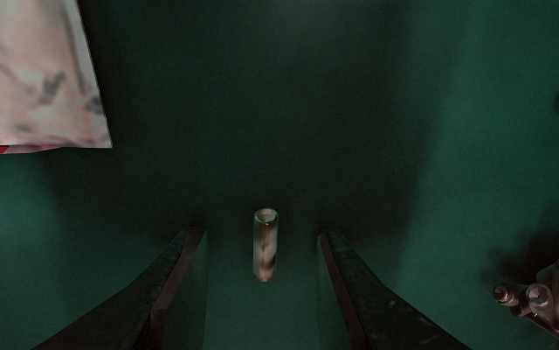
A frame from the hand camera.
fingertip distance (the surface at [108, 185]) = 3.5 cm
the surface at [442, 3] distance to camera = 11.2 cm
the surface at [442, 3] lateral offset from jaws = right 3.3 cm
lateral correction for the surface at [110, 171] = left
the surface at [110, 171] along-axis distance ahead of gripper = 0.6 cm
